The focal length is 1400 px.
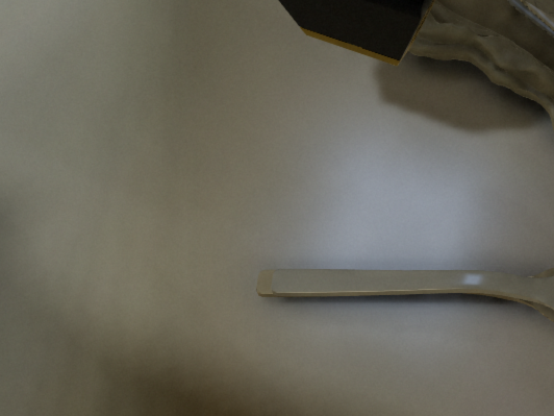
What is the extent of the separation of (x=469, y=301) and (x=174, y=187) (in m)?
0.11

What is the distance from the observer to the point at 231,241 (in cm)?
48.0

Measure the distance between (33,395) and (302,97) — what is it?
5.76 inches

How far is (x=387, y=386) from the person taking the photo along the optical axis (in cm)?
44.2

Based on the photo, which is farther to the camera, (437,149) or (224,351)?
(437,149)

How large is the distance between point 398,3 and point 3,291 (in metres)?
0.17

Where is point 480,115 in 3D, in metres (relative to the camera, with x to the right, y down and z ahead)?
(0.073, -0.033, 0.498)

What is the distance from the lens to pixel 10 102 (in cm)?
52.8

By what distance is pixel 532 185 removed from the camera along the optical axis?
0.48m

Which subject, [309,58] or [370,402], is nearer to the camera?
[370,402]

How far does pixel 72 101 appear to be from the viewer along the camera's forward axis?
52.5 cm

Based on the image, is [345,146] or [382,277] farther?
[345,146]

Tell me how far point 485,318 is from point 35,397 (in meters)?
0.15

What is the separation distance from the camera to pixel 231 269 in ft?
1.55

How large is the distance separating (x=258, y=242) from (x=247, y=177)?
1.10 inches

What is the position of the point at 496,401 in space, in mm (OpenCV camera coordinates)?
(68, 60, 434)

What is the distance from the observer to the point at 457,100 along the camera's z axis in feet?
1.65

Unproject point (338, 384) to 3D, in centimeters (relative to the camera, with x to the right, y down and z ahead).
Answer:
(2.0, 5.6, 44.4)

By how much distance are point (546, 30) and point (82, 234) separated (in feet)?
0.60

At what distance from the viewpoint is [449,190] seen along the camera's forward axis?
48.1cm

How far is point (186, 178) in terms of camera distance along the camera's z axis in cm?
49.8
